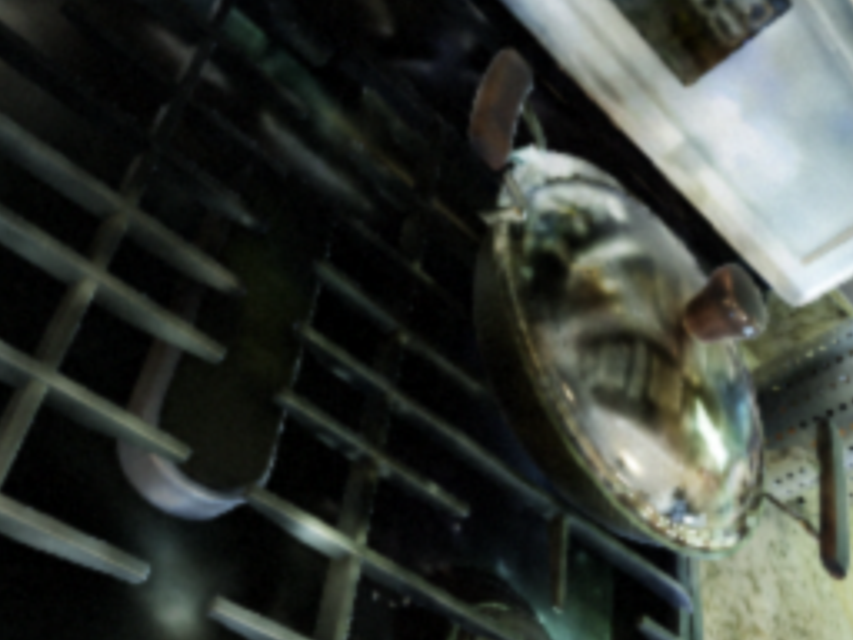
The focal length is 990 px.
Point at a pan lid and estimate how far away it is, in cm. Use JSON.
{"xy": [611, 351], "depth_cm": 53.6}
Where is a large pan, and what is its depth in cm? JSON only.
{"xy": [498, 85], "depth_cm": 51.4}
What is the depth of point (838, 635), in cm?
90.1
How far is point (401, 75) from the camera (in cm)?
67.6
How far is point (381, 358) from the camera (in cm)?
54.8
